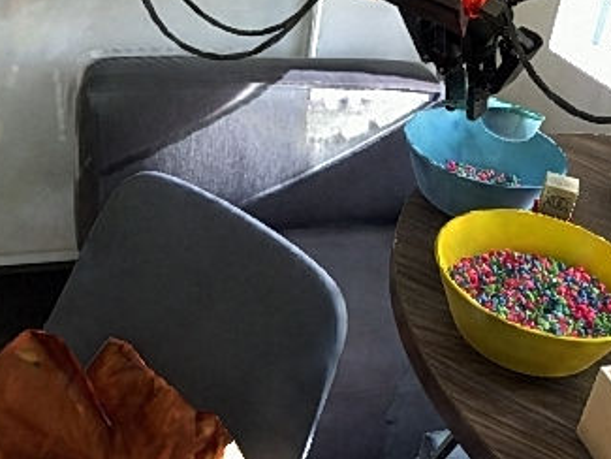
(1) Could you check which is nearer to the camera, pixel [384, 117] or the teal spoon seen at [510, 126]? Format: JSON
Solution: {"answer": "teal spoon seen at [510, 126]"}
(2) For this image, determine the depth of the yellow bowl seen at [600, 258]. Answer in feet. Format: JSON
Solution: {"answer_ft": 2.2}
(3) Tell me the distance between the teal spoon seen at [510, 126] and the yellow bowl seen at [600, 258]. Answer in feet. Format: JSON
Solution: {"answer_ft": 0.5}
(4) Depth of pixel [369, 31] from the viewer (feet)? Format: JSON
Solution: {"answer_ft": 7.1}
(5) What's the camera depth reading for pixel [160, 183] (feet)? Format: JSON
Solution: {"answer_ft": 4.2}
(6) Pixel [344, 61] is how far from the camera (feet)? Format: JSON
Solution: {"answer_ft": 6.6}
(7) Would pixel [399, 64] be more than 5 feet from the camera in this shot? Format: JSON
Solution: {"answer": true}
